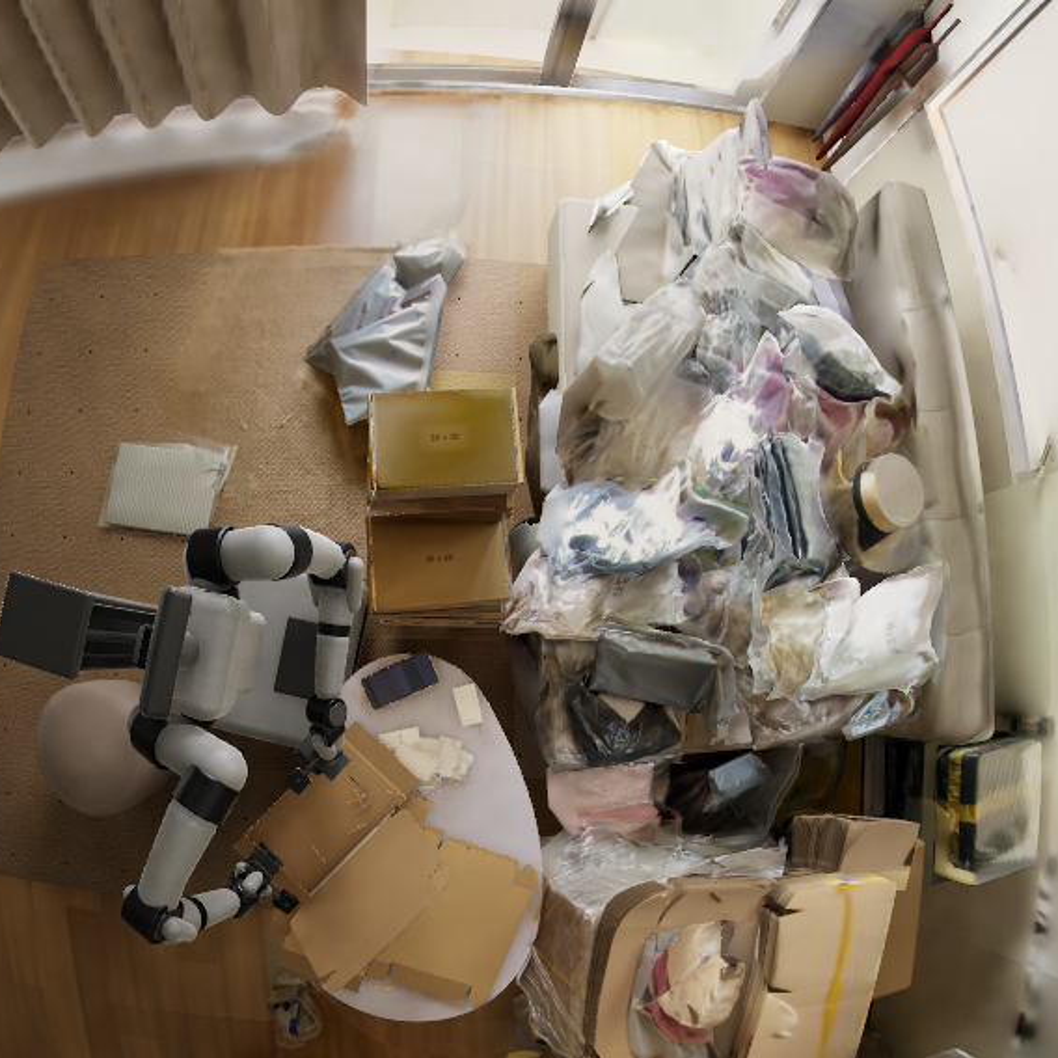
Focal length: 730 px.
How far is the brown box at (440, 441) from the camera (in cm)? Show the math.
Real span ≈ 30.7 cm
Opposite edges: (368, 445), (519, 437)
Span in the image = sqrt((519 - 368)^2 + (445 - 437)^2) = 151 px
Distance = focal length * real span / span in the image = 730 * 30.7 / 151 = 148.4 cm
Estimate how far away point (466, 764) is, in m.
1.578
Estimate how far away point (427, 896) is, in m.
1.285
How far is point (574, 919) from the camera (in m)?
1.399
